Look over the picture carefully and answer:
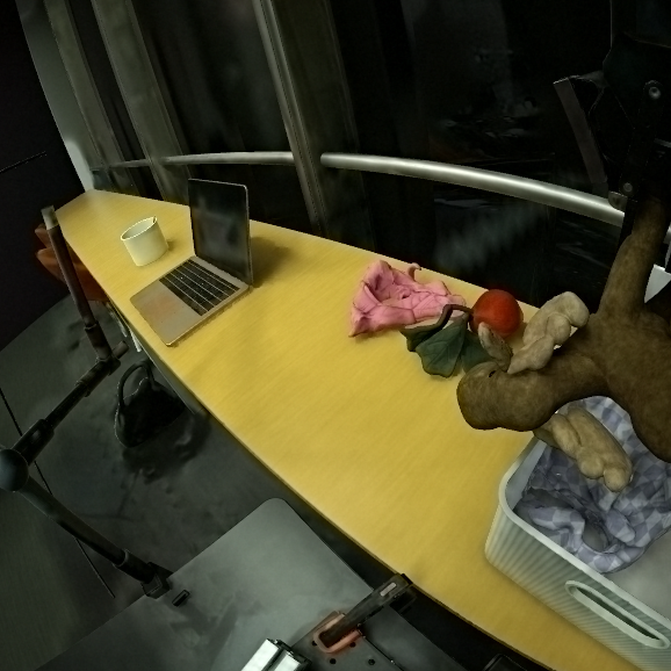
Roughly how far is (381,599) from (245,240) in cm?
65.8

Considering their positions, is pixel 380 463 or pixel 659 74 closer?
pixel 659 74

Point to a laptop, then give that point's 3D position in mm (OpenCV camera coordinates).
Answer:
(196, 287), at (-316, -110, 814)

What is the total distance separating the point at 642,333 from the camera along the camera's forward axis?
161mm

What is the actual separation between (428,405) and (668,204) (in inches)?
14.90

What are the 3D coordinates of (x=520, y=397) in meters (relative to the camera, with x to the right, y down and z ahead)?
(0.098, 0.033, 0.180)

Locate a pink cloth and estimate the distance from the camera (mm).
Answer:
(425, 307), 590 mm

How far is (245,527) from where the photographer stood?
0.389 metres

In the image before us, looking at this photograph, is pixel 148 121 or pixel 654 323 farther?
pixel 148 121

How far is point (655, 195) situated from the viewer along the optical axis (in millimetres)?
149

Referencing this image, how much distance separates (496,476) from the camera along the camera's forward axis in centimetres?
38.5

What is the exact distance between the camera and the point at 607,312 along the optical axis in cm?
17.8

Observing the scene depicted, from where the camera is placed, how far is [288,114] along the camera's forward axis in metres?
0.735

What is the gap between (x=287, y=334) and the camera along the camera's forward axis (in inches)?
25.32

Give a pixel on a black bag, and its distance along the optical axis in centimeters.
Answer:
(129, 431), 143.1 centimeters

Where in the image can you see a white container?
[143, 237]

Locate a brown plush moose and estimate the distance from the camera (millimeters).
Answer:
(657, 334), 156 millimeters

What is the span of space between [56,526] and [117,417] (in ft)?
2.040

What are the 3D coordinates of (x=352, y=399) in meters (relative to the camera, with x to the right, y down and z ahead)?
(0.023, 0.089, 0.513)

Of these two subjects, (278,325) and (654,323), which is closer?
(654,323)

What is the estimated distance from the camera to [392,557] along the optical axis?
1.132ft

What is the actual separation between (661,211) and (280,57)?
76.5cm
